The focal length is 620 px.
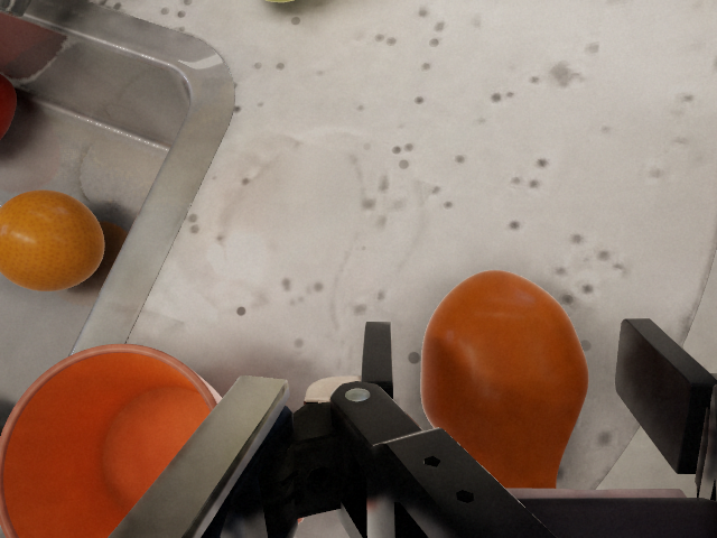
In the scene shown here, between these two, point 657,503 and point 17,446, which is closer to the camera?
point 657,503

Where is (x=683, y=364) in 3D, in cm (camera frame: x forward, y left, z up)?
(13.2, -7.0, -2.0)

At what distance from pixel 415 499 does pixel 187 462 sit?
3.4 cm

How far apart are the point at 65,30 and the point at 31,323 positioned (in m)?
0.126

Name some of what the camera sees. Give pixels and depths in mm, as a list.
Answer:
- orange fruit (33, 250): 237 mm

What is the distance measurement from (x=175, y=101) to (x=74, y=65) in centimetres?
4.6

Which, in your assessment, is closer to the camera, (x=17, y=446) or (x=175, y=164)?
(x=17, y=446)

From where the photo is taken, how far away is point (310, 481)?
0.120 meters

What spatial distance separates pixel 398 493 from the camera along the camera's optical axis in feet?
0.303

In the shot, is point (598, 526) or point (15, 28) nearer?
point (598, 526)

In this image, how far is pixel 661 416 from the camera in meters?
0.137

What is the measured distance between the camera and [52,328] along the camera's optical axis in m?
0.270

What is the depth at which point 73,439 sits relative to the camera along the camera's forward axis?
174mm

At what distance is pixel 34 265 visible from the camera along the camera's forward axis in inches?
9.43

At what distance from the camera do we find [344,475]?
0.119 metres

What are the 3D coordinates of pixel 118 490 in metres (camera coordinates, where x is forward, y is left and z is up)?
(0.184, 0.072, -0.066)

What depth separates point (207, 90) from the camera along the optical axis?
0.703 ft
